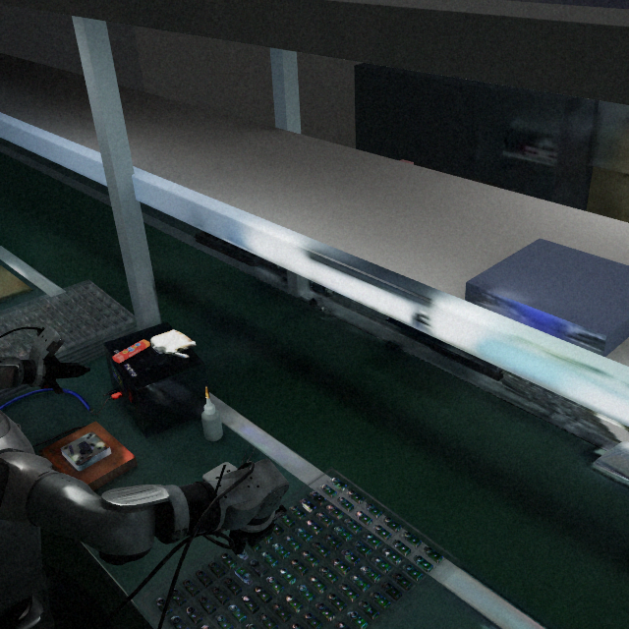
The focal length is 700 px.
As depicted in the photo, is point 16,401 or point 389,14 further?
point 16,401

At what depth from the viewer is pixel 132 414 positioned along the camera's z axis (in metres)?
1.422

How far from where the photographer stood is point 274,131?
5.277ft

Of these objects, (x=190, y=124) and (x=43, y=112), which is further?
(x=43, y=112)

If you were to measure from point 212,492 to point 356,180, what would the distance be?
68.9 cm

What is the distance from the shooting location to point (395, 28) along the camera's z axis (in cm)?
53.5

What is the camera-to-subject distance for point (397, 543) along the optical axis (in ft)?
3.681

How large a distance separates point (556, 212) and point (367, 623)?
0.698 m

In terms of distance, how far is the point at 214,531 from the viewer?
2.812ft

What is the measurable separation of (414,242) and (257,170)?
0.445 meters

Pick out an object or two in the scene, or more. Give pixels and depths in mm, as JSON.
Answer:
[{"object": "black power supply", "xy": [159, 386], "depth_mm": 1345}, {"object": "white squeeze bottle", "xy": [213, 420], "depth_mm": 1338}]

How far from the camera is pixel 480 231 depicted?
43.12 inches

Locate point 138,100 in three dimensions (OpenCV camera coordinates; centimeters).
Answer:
(-48.0, -58.1, 191.5)

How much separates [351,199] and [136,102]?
0.933 metres

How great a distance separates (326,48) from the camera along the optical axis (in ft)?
1.951

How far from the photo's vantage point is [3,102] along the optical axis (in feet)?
6.462

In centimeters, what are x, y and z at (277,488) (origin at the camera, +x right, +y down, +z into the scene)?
(-4.7, 22.3, 89.9)

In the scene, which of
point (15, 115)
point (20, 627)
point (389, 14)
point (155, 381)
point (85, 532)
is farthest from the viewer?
point (15, 115)
